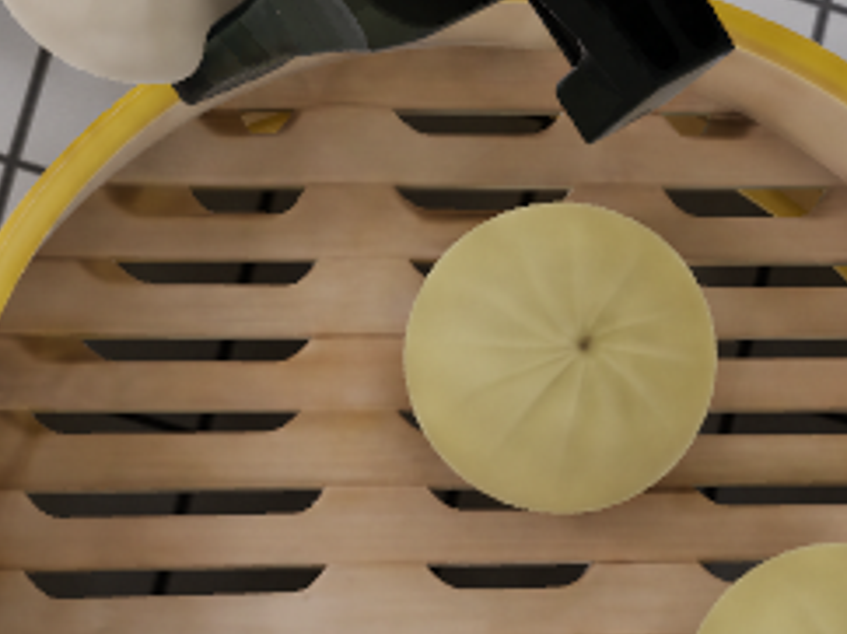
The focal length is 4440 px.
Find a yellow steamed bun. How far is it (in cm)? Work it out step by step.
Location: (582, 345)
Endpoints: (451, 247), (671, 467)
Span in the image = sqrt((671 - 451)^2 + (467 - 247)^2) = 311 px
Real span: about 5.4 cm
Distance from the camera = focal length * real span / span in the image = 4440 * 5.4 / 311 = 77.1 cm
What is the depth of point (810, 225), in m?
0.821
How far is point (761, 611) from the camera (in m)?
0.767
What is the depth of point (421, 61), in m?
0.813
